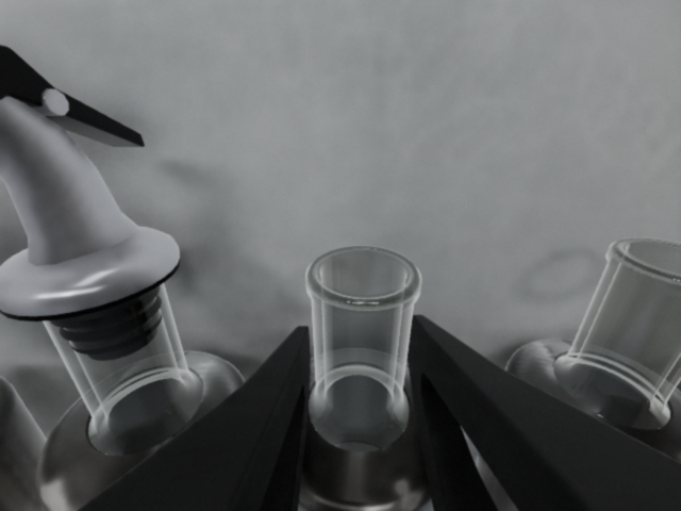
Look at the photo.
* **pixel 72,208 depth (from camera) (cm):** 6
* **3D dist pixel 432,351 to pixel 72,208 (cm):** 7
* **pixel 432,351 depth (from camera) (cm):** 7
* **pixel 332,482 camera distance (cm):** 8
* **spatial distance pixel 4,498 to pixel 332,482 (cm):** 10
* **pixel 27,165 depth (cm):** 5
